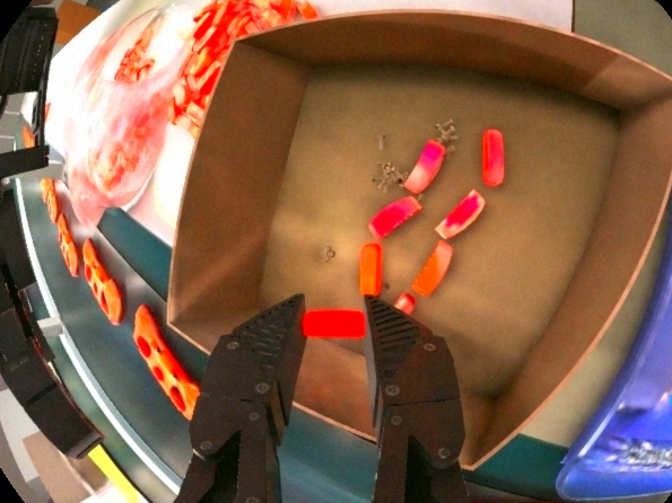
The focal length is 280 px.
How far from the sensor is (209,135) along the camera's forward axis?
0.474 ft

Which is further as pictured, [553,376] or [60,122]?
[60,122]

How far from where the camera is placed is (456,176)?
153mm

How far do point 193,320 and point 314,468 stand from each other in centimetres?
18.6

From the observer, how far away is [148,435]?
357 mm

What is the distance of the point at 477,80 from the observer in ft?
0.46

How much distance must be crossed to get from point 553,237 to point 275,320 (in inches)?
6.49

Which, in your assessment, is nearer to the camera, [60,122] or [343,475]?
[343,475]

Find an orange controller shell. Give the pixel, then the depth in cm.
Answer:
(146,317), 25.3 cm

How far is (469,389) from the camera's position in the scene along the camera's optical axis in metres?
0.16

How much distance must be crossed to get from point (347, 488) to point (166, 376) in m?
0.23

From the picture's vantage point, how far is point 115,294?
0.29 meters

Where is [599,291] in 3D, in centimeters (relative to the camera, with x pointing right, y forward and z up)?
(12.7, 9.0, -1.9)

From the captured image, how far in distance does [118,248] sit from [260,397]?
1.214 ft

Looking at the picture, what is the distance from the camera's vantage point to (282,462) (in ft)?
0.75

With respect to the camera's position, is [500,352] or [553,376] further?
[500,352]

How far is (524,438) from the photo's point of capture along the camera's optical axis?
147 millimetres

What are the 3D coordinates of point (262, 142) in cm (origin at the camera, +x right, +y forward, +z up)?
(-4.9, 17.2, 7.2)

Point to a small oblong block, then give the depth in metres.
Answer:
(446, 230), 0.148 metres
